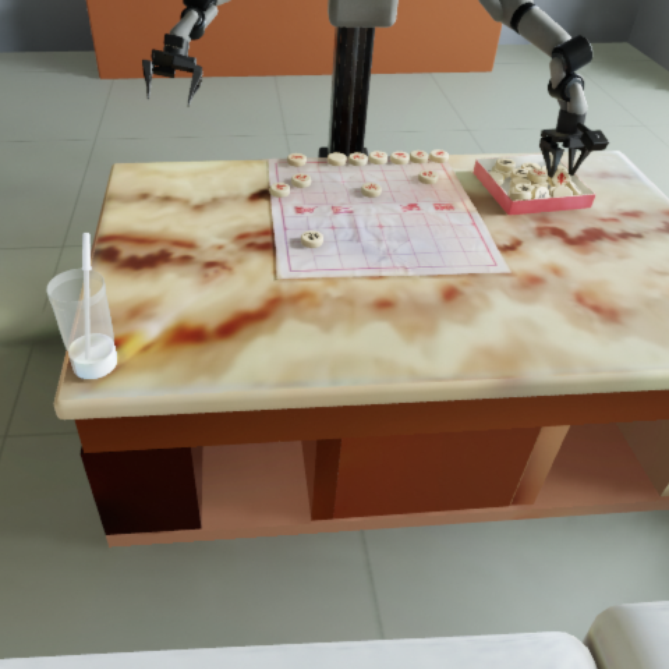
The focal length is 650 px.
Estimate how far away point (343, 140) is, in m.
1.980
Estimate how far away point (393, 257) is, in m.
1.308
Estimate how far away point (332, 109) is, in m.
1.931
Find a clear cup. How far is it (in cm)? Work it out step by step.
Location: (91, 336)
Edges: (73, 269), (88, 360)
Span in pixels = √((88 - 73)² + (360 - 269)²) = 92 px
Real span ≈ 14.3 cm
Distance = focal length × real span / span in pixels = 650 × 14.3 / 92 = 101.0 cm
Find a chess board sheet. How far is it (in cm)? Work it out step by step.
Location: (353, 247)
Edges: (273, 218), (479, 214)
Span in pixels = √((479 - 273)² + (218 - 214)²) = 206 px
Real span ≈ 45.1 cm
Distance = focal length × real span / span in pixels = 650 × 45.1 / 206 = 142.3 cm
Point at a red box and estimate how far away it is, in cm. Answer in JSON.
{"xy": [484, 169], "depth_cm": 152.4}
